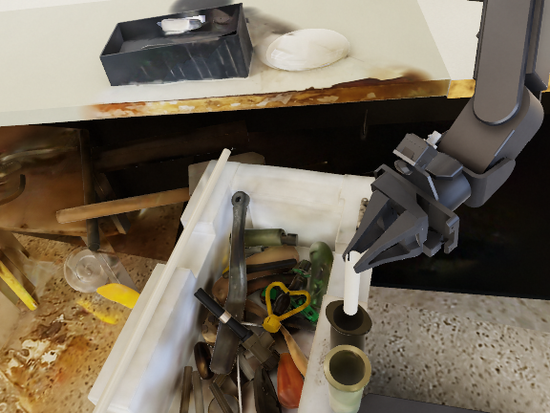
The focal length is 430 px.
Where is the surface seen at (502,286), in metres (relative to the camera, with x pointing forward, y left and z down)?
(1.026, -0.528, 0.185)

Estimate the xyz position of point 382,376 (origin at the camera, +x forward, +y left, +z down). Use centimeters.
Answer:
(124.5, -30.5, 48.2)

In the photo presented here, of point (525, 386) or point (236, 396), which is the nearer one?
point (236, 396)

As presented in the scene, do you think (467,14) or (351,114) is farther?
(351,114)

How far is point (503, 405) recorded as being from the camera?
1.168m

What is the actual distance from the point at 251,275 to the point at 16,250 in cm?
109.7

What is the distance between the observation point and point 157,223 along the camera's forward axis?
1.710m

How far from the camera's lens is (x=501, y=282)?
1.032 metres

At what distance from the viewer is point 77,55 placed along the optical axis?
793mm

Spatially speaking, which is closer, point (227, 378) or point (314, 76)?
point (314, 76)

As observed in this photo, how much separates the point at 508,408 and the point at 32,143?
1.568m

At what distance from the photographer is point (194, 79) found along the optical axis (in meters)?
0.696

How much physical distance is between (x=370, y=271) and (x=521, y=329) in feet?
2.733

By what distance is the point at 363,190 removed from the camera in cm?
82.1

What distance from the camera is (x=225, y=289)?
33.00 inches

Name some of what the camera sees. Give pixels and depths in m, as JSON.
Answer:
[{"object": "olive sleeve", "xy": [344, 378], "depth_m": 0.560}, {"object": "black open-topped box", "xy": [203, 41], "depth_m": 0.696}, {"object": "white oval dome", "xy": [321, 54], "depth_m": 0.681}, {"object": "dark gray wrench", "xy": [236, 290], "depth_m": 0.796}]

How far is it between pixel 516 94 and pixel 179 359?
630 mm

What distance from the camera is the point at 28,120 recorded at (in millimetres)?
707
